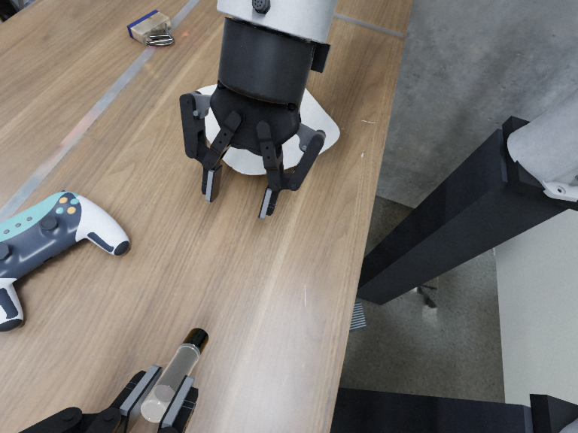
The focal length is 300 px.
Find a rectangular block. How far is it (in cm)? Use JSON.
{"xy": [154, 26], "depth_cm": 57.6}
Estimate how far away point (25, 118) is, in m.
0.46
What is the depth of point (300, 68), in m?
0.23
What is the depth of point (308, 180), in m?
0.48
